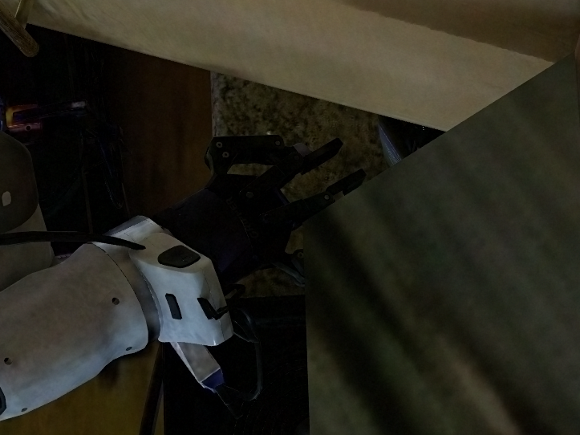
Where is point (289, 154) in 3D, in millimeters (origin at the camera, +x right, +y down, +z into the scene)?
(-1, -49, 1240)

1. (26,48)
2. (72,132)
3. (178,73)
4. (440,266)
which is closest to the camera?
(440,266)

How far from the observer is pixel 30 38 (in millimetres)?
1073

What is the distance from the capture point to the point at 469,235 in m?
0.795

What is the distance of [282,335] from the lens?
163.6 centimetres

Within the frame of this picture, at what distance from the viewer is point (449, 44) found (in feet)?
2.958

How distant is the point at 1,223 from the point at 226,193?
180 millimetres

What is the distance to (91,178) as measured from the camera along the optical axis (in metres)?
2.582

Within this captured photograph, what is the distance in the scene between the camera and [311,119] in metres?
1.728

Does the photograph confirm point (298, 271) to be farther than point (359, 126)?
No

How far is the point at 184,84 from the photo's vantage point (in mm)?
2714

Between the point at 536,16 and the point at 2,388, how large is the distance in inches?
18.72

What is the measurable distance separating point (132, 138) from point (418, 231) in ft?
6.337

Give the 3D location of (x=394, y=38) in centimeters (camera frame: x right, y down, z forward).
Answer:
(6.1, -10.4, 92.1)

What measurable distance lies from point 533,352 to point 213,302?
37.7cm

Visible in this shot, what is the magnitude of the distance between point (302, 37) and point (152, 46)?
17.3 centimetres

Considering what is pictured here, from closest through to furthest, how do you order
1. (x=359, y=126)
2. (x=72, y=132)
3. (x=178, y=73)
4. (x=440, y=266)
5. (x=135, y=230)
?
(x=440, y=266) < (x=135, y=230) < (x=359, y=126) < (x=72, y=132) < (x=178, y=73)

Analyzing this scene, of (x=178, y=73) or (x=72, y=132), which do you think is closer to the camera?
(x=72, y=132)

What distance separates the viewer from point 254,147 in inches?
48.38

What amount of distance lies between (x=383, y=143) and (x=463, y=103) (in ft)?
1.901

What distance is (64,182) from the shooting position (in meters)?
1.858

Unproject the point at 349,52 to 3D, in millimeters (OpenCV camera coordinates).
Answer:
(37, -102, 980)

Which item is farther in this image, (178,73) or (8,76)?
(178,73)
